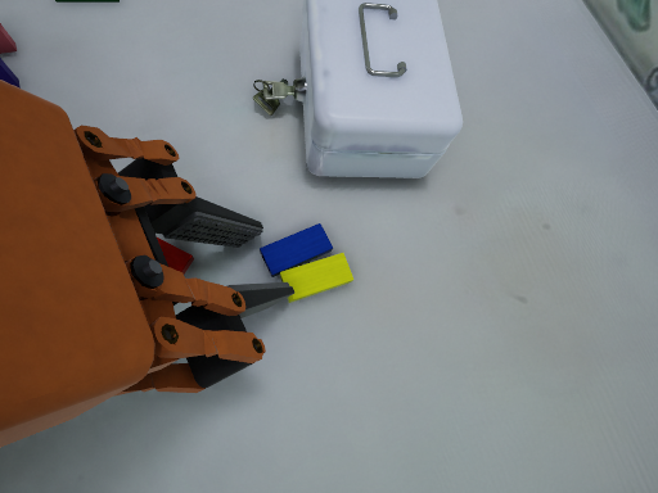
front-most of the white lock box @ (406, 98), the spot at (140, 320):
The spot at (140, 320).
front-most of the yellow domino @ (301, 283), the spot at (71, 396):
The spot at (71, 396).
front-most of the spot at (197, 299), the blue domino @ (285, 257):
The spot at (197, 299).
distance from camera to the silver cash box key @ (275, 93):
10 inches.
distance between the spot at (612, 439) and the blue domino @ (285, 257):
9 inches.
